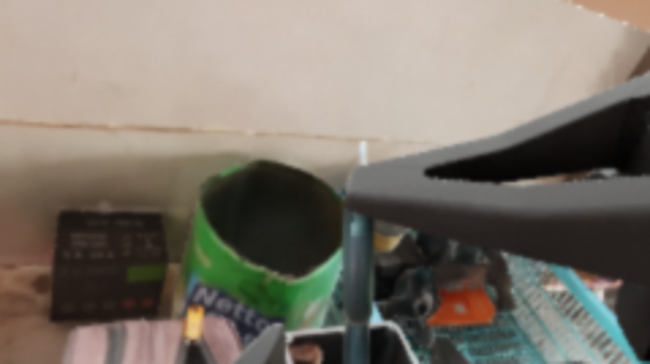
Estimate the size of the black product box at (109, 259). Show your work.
Actual span ≈ 10.1 cm
Opposite edges: (107, 317), (111, 212)
Apparent span = √((111 − 107)² + (317 − 212)²) = 105 px
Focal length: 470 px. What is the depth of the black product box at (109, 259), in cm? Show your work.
Distance from the camera = focal length × actual span ÷ apparent span = 470 × 10.1 ÷ 105 = 45.2 cm
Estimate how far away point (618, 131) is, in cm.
10.0
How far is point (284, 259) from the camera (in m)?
0.56
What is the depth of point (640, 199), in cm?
6.5
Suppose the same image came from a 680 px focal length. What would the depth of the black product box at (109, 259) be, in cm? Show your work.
Distance from the camera = focal length × actual span ÷ apparent span = 680 × 10.1 ÷ 105 = 65.4 cm
